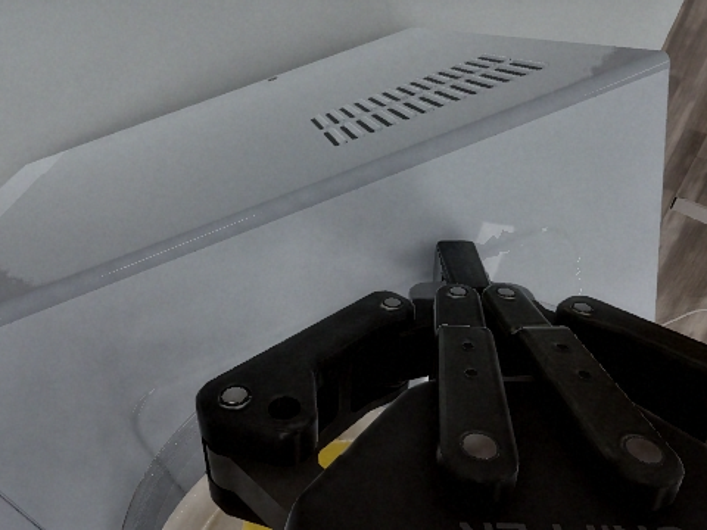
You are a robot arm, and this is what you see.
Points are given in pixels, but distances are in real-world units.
The vector from the point at (19, 209) to the point at (149, 305) has a length of 13.2 cm.
The distance between the lens and the point at (569, 320) is 11.8 cm.
Of the point at (240, 153) and the point at (657, 492), the camera is farther from the point at (240, 153).
